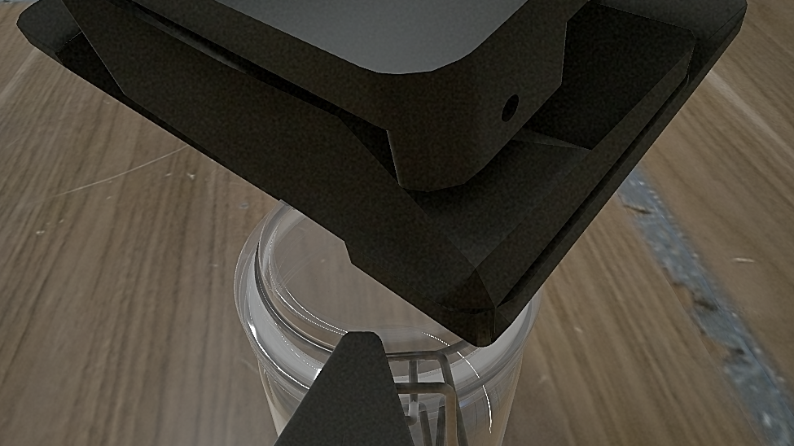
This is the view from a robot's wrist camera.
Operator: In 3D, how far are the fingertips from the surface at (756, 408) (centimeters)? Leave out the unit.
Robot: 18.8
